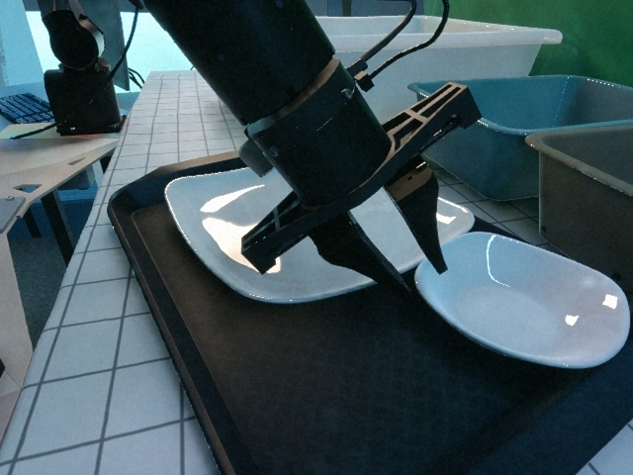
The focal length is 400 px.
Distance of the surface at x=346, y=82 from camera < 0.099 m? Return a boolean.
False

what is distance between the white dish at pixel x=524, y=298 and the surface at x=422, y=345
In m, please.
About 0.098 m

What depth would a depth sensor at the camera report for the white dish at pixel x=524, y=298? In m, please.
About 0.302 m

Depth estimate for the surface at x=289, y=15, please. In m, please.
About 0.158 m

